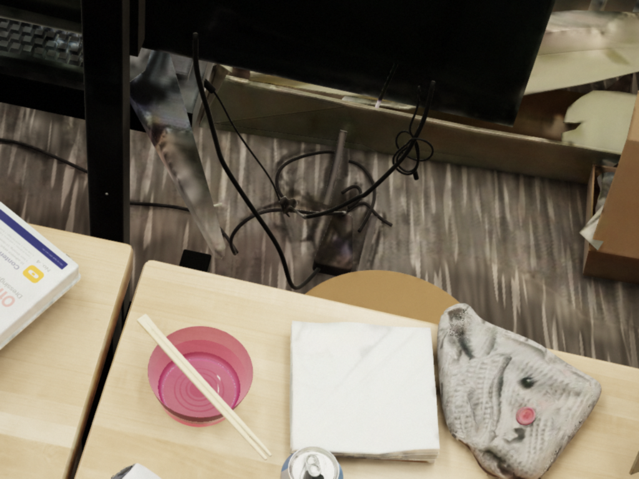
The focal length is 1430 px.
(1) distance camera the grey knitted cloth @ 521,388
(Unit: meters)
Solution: 1.67 metres
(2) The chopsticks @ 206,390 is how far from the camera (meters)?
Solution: 1.60 metres
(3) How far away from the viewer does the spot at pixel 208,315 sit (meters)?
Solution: 1.72 metres
